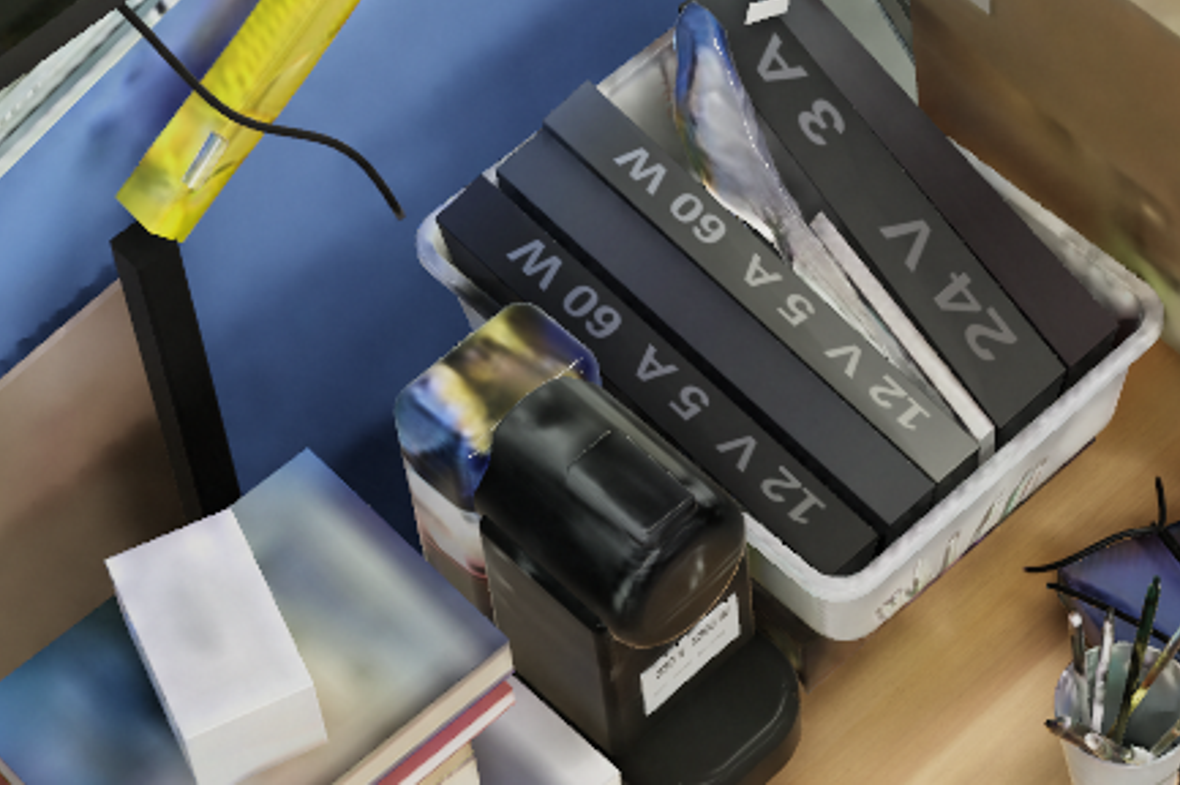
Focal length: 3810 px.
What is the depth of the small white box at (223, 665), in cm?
196.5
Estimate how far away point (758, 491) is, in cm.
207.3
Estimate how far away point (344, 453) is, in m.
2.631
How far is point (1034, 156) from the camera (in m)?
2.280
